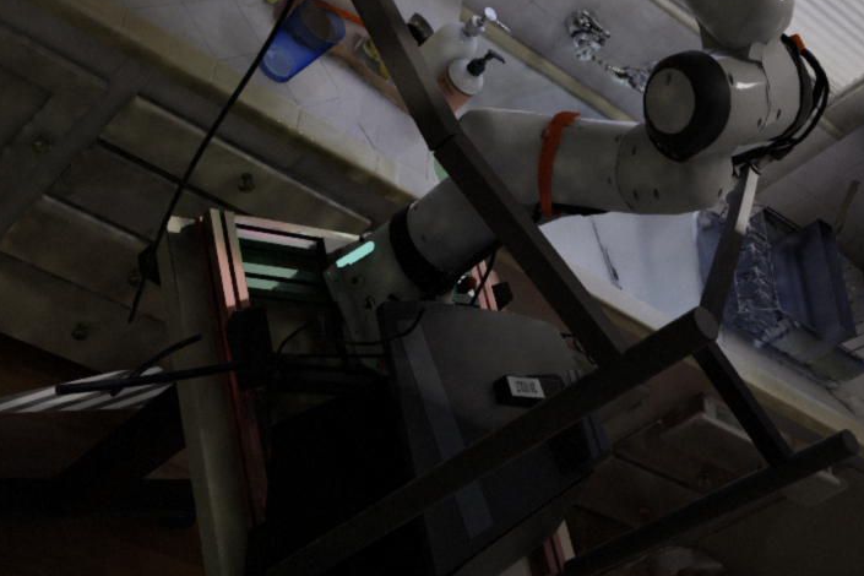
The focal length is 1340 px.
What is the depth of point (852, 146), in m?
2.99
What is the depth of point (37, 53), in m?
1.98
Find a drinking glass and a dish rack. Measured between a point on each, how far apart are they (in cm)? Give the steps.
Drinking glass: pixel (311, 17), depth ≈ 212.8 cm
Dish rack: pixel (805, 315), depth ≈ 280.5 cm
Difference across the image ≈ 105.8 cm
Depth difference = 280.5 − 212.8 = 67.7 cm
Straight-line distance = √(difference across the image² + depth difference²) = √(105.8² + 67.7²) = 125.6 cm
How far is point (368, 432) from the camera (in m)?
1.65
